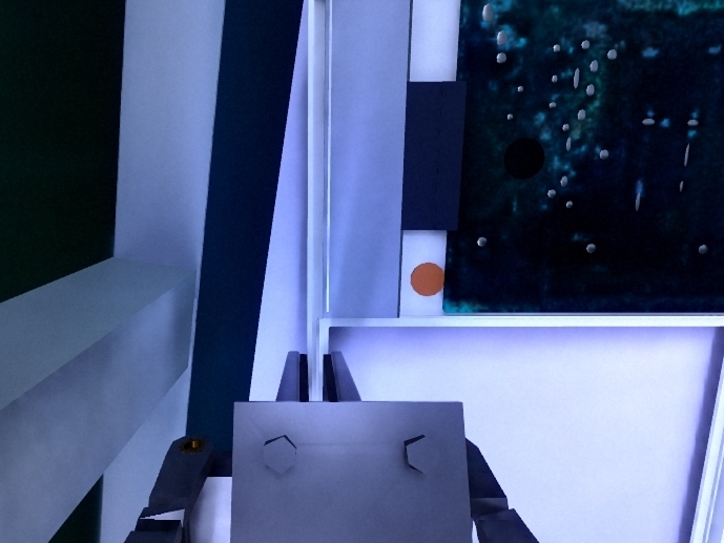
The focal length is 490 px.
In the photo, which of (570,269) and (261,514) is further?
(570,269)

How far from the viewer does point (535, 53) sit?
0.171 meters

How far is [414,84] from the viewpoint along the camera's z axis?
16.8 centimetres

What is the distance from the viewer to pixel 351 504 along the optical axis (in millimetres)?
56

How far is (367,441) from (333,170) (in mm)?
127

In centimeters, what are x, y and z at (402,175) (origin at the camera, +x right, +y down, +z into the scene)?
(1.4, -3.4, 17.5)

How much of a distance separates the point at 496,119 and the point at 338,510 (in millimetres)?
151

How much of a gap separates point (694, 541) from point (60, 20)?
0.348 m

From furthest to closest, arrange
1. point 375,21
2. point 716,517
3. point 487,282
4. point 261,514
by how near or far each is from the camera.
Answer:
point 716,517 → point 487,282 → point 375,21 → point 261,514

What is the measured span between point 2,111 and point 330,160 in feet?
0.513

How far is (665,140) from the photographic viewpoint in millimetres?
184

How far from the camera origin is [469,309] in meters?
0.189

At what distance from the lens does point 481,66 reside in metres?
0.170

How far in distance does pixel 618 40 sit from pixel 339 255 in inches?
4.65

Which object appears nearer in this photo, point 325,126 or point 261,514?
point 261,514

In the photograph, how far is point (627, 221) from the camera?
189 millimetres

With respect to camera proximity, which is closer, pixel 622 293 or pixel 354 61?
pixel 354 61

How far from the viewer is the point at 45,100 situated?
198 mm

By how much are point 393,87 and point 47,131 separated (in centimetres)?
15.5

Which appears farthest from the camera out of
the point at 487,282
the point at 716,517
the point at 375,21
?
the point at 716,517

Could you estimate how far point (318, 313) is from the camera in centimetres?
18.5

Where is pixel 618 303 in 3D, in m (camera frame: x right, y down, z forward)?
(0.094, 0.011, 0.195)

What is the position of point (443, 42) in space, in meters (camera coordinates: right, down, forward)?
(0.027, -0.078, 0.169)
